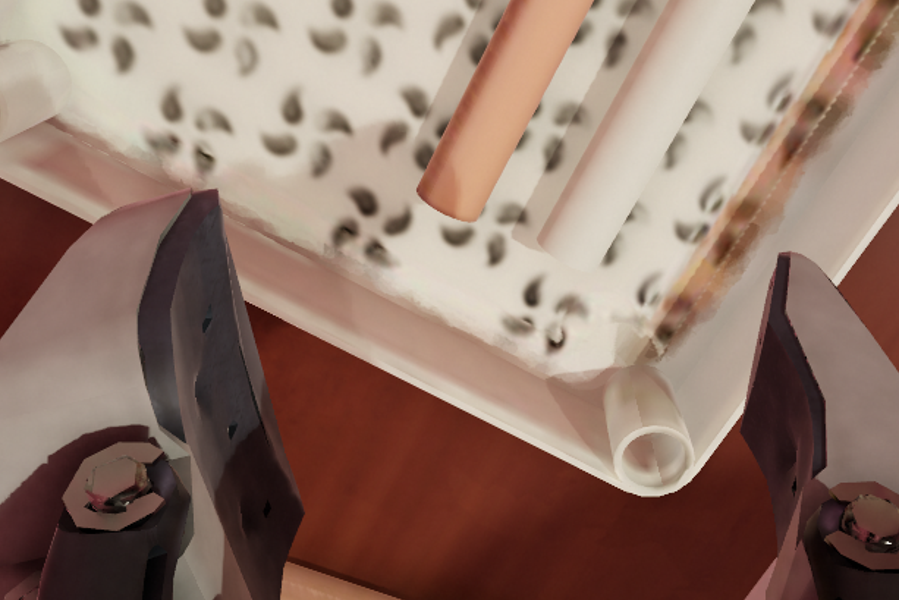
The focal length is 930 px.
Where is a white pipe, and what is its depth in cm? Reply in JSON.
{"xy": [665, 68], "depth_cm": 18.8}
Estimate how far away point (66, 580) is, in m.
0.069
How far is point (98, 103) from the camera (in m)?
0.211
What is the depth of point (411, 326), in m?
0.221
